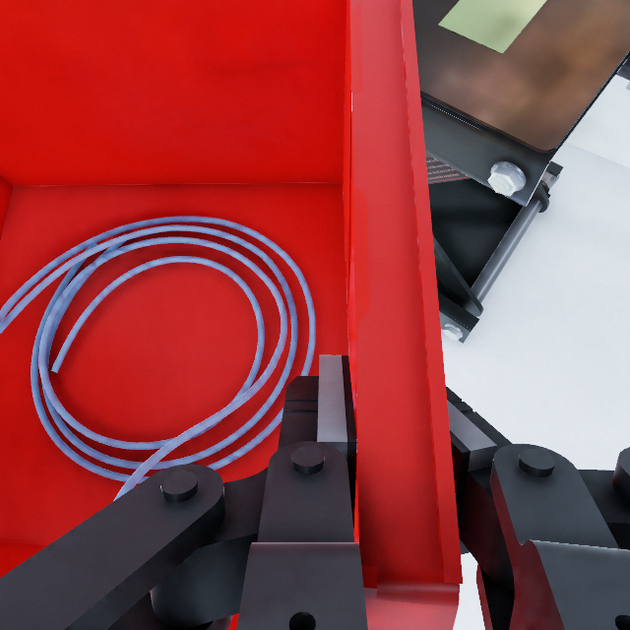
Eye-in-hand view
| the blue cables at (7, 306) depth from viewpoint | 223 mm |
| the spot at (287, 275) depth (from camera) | 242 mm |
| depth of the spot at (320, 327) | 231 mm |
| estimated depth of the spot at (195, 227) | 249 mm |
